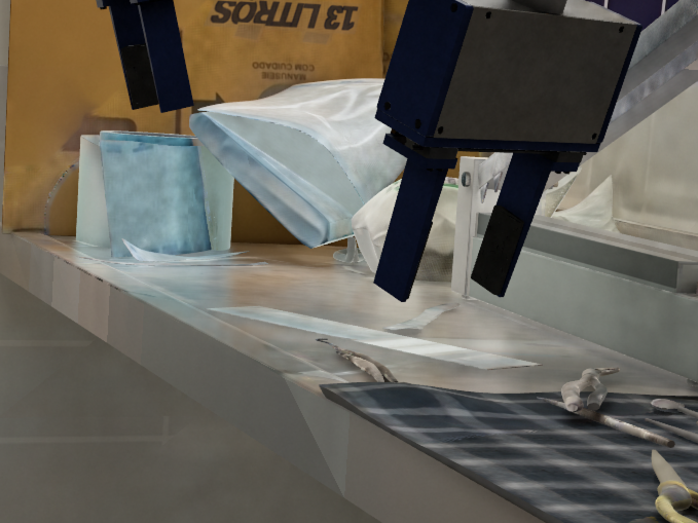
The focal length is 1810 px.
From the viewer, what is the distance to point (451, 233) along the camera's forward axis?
1534mm

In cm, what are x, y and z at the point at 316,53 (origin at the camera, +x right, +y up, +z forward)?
(-3.3, 21.1, 183.5)

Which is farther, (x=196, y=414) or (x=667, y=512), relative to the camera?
(x=196, y=414)

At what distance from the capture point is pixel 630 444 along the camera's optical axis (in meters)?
0.85

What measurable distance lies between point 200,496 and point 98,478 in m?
0.12

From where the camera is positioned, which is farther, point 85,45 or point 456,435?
point 85,45

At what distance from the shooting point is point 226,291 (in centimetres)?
138.2

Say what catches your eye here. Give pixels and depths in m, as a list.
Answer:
- pale blue-grey strip [430,311]: 1.323 m
- thin metal rod [632,432]: 0.873 m
- flat rectangular strip [464,359]: 1.101 m
- yellow handled scissors [671,492]: 0.707 m
- steel probe [683,433]: 0.874 m
- steel extraction forceps [594,374]: 1.016 m

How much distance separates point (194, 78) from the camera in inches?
70.62

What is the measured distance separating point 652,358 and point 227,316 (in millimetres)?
300

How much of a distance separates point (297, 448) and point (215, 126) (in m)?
0.71

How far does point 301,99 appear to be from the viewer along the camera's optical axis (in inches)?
69.62

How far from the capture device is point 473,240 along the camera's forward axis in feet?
4.60

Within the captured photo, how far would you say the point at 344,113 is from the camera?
5.583ft

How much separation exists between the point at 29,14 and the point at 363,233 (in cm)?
43.0

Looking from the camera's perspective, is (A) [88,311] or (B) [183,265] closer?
(A) [88,311]

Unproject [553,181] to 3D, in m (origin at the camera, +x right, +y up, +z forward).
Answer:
(0.157, 0.062, 1.387)

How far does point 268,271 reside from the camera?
154.2 cm
